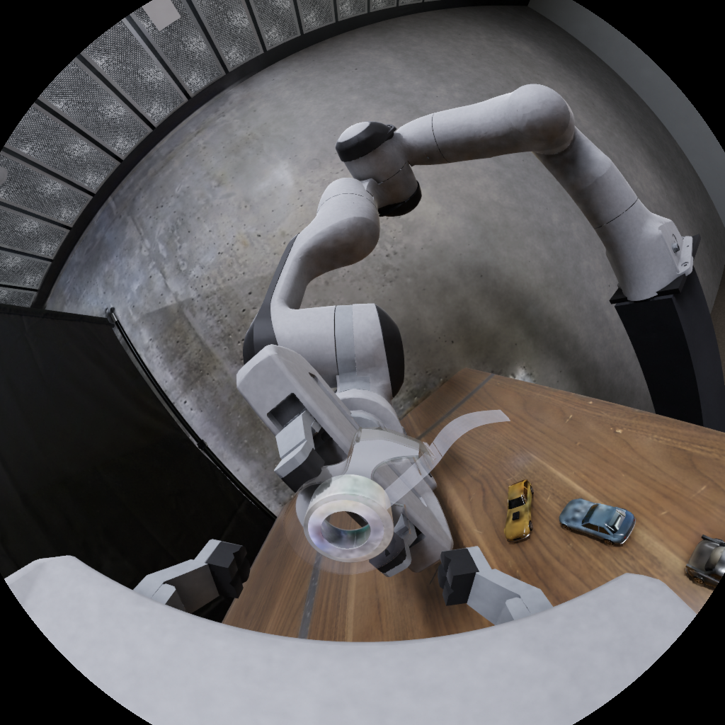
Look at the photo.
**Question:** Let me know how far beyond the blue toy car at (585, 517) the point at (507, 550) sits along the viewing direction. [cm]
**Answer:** Close to 4.8 centimetres.

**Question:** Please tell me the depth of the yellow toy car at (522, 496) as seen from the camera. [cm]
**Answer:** It's roughly 23.4 centimetres from the lens.

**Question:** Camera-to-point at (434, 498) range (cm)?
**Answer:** 22.8 centimetres or so.

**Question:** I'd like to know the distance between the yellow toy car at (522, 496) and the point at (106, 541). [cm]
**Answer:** Close to 65.7 centimetres.

